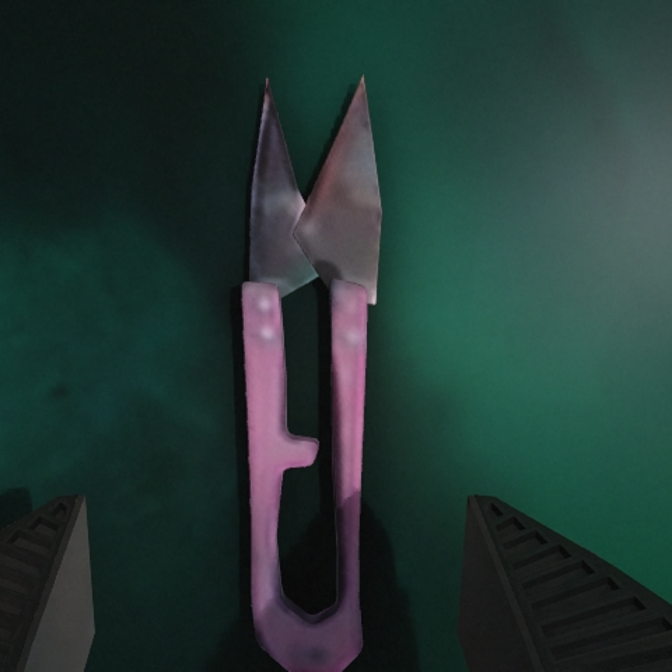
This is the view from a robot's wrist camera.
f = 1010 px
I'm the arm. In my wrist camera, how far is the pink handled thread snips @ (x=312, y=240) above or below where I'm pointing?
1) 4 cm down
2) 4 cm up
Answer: 2)
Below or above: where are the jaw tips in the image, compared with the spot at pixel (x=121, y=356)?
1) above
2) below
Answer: 2)
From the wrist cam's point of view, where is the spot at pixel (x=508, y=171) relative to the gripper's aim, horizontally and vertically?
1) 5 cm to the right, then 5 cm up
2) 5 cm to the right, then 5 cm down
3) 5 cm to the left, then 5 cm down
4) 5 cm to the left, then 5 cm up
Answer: 1)
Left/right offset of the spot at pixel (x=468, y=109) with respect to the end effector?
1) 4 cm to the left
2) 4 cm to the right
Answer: 2)
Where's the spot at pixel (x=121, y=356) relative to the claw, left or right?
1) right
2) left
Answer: 2)
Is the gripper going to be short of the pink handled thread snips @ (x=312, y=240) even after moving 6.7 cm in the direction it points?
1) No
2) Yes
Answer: 1)
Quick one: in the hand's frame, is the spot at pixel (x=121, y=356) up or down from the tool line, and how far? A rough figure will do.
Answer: 2 cm up
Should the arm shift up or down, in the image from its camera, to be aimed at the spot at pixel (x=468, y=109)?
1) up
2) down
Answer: 1)
